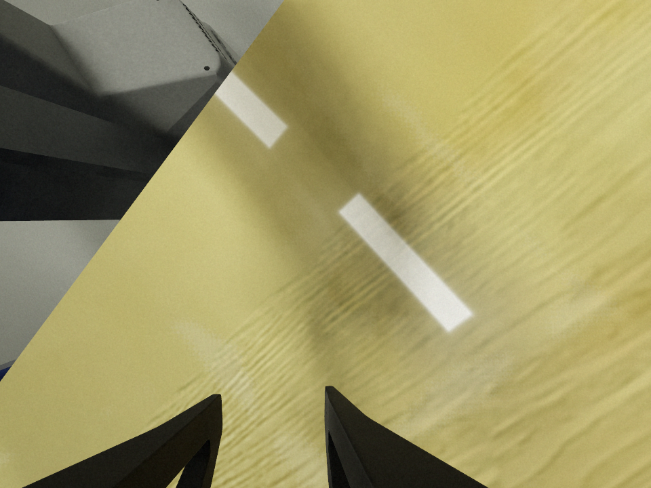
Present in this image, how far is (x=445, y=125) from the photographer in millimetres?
180

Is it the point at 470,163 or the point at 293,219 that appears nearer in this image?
the point at 470,163

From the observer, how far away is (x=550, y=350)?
7.07 inches

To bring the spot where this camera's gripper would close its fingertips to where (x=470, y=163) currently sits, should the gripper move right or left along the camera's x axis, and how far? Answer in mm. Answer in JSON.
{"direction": "right", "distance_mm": 96}

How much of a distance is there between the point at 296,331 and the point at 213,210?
9.8cm

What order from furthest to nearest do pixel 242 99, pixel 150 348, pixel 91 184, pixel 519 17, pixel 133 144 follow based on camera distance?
pixel 133 144
pixel 91 184
pixel 150 348
pixel 242 99
pixel 519 17

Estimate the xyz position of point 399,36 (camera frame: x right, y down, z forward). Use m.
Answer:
(0.040, -0.114, 0.181)

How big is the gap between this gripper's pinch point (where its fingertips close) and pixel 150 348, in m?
0.167

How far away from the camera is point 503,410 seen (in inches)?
7.35

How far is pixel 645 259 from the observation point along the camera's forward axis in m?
0.168

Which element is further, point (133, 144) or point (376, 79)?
point (133, 144)

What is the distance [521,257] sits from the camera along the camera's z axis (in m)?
0.178

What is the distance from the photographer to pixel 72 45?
54.6cm

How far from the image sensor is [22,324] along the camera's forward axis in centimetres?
124.2

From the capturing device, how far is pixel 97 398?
0.247 meters

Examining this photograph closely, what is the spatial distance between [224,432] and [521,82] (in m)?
0.281

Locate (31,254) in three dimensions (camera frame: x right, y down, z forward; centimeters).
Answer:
(-117.9, 4.1, 120.1)

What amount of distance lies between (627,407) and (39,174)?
1.756ft

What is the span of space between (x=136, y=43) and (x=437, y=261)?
27.25 inches

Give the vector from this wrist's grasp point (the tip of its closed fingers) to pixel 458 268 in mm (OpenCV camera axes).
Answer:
(91, -43, 73)

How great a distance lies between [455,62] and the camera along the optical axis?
177 mm

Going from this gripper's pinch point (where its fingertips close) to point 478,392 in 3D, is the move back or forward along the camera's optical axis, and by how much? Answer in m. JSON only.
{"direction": "forward", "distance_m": 0.077}

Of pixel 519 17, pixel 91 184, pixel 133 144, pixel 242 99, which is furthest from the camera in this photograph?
pixel 133 144

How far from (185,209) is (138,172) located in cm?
33.6

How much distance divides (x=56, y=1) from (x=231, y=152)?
1493 mm

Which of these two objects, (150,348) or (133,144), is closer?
(150,348)

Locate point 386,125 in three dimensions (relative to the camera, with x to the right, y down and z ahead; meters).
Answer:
(0.033, -0.068, 0.186)
